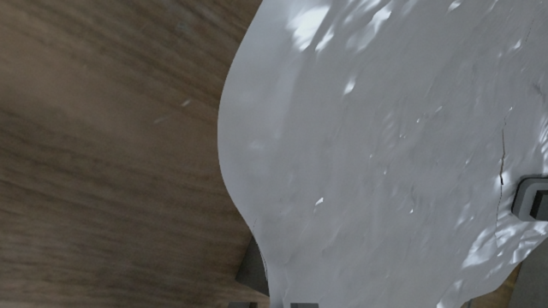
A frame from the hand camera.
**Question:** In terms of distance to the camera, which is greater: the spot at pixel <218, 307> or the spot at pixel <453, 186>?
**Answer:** The spot at pixel <218, 307>.

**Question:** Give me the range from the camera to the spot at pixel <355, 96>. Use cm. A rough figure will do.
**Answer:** Around 19 centimeters.

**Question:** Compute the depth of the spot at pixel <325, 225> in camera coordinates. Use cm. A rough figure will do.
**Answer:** Around 19 centimeters.

